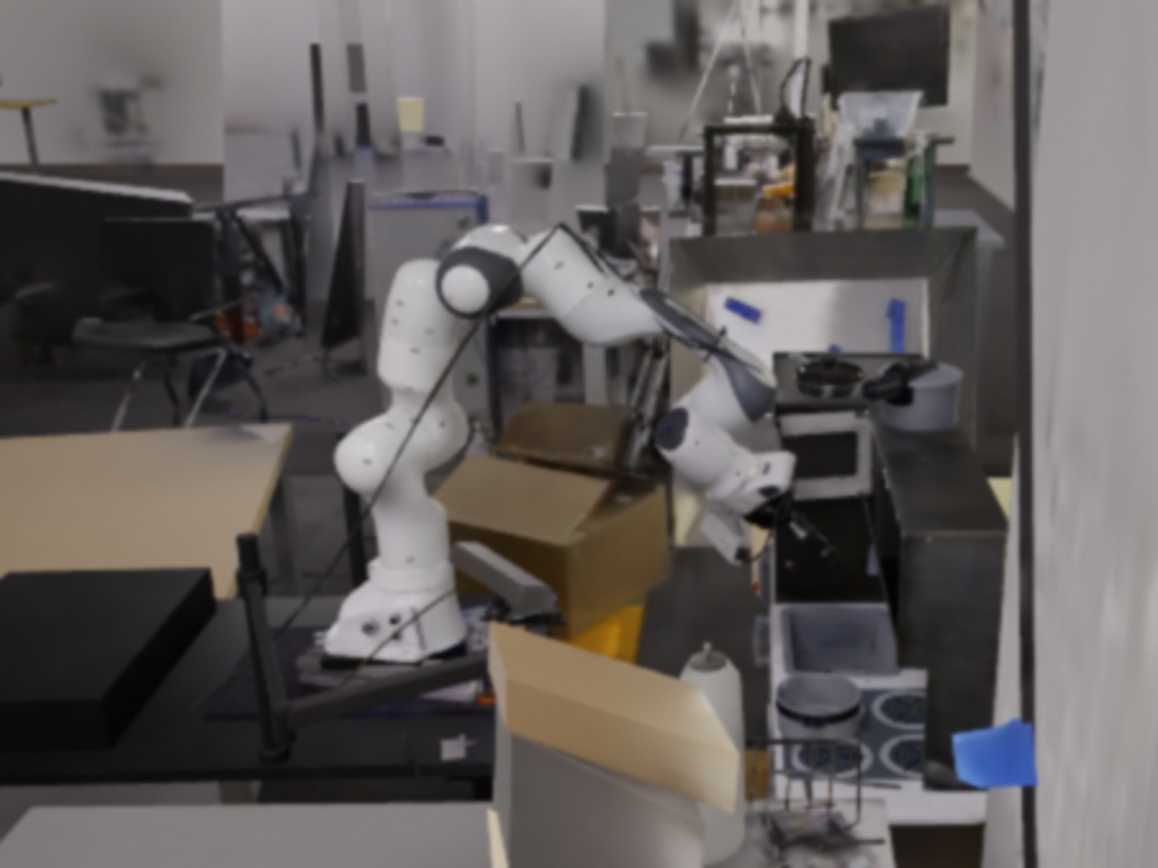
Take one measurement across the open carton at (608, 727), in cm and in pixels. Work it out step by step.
Real span ≈ 8.5 cm
Opposite edges: (595, 764), (631, 665)
Apparent span = sqrt((631 - 595)^2 + (764 - 665)^2) = 105 px
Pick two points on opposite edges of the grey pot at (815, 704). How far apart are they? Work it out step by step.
Real span ≈ 11.9 cm
Opposite edges: (776, 704), (859, 704)
Apparent span = 859 - 776 = 83 px
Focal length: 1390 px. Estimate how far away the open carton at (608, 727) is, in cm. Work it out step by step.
Depth = focal length * real span / apparent span = 1390 * 8.5 / 105 = 112.5 cm
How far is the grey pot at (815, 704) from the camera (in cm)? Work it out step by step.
Depth = focal length * real span / apparent span = 1390 * 11.9 / 83 = 199.3 cm
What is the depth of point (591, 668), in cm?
111.9
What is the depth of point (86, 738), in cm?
207.1
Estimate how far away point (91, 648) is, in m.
2.199
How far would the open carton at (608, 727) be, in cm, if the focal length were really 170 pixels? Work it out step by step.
Depth = focal length * real span / apparent span = 170 * 8.5 / 105 = 13.8 cm
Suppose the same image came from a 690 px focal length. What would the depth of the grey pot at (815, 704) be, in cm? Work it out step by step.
Depth = focal length * real span / apparent span = 690 * 11.9 / 83 = 98.9 cm
